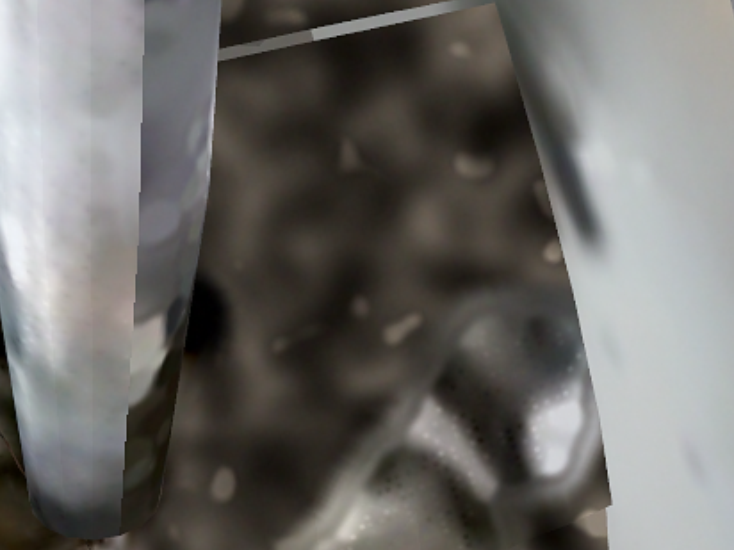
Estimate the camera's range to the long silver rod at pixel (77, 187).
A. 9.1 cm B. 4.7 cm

A.

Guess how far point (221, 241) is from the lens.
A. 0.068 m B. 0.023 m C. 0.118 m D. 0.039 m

C.

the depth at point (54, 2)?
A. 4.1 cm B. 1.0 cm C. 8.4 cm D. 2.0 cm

C.

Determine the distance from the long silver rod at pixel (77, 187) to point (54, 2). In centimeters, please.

1.4 cm.

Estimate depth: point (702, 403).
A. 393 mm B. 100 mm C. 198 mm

B.

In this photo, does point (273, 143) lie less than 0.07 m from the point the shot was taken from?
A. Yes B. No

B.

